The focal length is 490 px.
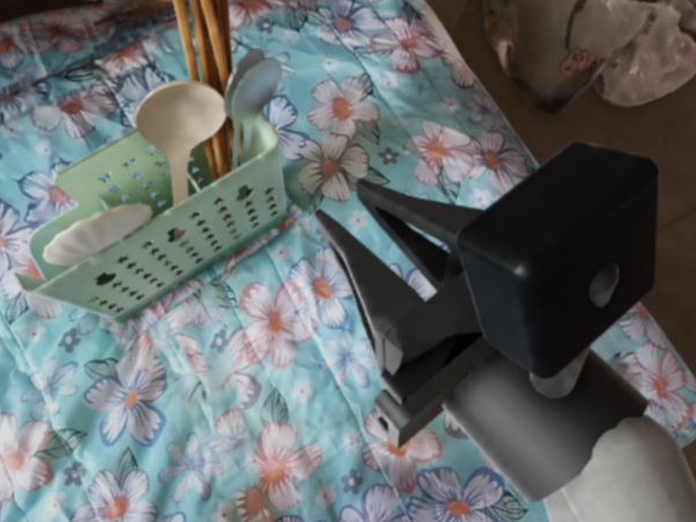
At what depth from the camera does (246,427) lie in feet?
1.392

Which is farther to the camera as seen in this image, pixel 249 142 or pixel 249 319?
pixel 249 319

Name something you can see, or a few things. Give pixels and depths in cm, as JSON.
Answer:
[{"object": "white rice paddle", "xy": [80, 248], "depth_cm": 28.7}, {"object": "beige soup spoon", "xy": [199, 107], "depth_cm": 33.7}]

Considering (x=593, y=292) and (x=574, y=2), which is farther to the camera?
(x=574, y=2)

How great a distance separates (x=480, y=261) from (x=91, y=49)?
53.3 centimetres

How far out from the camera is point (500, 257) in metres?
0.104

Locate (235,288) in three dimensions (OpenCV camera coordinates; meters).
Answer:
(-0.105, 0.026, 0.453)

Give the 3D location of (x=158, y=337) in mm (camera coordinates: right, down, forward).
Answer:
(-171, 69, 435)

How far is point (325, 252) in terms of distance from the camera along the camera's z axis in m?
0.469

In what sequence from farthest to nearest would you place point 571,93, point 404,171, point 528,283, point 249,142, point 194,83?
point 571,93 → point 404,171 → point 249,142 → point 194,83 → point 528,283

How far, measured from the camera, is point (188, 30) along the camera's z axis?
300 millimetres

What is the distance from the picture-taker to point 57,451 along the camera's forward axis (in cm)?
39.9

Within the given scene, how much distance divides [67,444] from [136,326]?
4.43 inches

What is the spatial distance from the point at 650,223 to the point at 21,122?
0.528 metres

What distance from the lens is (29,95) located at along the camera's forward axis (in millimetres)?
470

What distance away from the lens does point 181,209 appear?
327 mm

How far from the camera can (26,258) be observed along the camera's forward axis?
16.97 inches

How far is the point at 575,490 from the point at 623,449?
20mm
